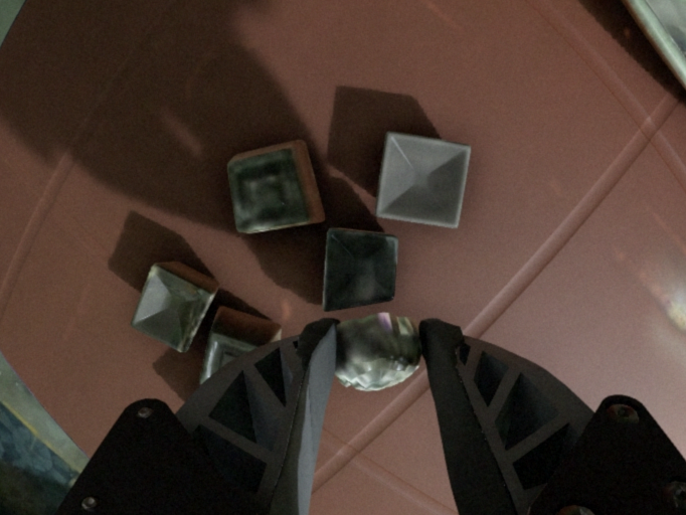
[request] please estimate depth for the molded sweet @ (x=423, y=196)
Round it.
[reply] 12 centimetres
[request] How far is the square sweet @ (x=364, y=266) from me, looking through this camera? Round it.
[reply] 13 centimetres
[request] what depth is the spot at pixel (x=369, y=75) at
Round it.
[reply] 13 centimetres
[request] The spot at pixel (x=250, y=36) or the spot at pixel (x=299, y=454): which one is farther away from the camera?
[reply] the spot at pixel (x=250, y=36)
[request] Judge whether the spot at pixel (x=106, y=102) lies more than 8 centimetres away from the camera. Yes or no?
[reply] yes
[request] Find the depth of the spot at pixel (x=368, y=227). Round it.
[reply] 14 centimetres
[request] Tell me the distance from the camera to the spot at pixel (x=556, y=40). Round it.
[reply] 12 centimetres
